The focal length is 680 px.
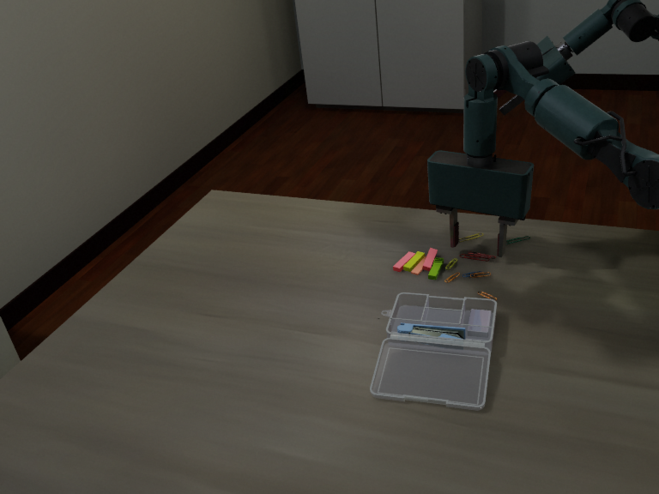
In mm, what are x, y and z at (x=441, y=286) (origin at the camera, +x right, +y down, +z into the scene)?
(173, 62, 1051)

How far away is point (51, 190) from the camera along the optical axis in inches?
98.33

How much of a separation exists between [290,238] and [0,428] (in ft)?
1.814

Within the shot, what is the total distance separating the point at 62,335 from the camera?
1.050 metres

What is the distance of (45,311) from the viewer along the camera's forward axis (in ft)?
8.042

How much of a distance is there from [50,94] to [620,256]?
2083 mm

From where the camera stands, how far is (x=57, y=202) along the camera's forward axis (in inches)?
99.66

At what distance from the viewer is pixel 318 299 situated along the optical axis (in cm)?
105.7

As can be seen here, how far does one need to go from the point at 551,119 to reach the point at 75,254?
218.8 centimetres

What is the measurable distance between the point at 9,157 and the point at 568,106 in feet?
6.614

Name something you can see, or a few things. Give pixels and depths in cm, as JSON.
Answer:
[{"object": "clear plastic compartment box", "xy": [433, 377], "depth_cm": 87.3}]

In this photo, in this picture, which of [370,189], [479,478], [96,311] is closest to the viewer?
[479,478]

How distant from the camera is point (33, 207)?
2.431 meters

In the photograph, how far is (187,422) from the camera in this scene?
863mm

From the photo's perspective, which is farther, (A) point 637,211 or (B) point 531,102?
(A) point 637,211

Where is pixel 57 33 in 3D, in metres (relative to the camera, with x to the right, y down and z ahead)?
(-0.975, -0.769, 2.445)

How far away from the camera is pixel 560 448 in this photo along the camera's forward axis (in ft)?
2.508

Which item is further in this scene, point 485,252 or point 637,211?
point 637,211
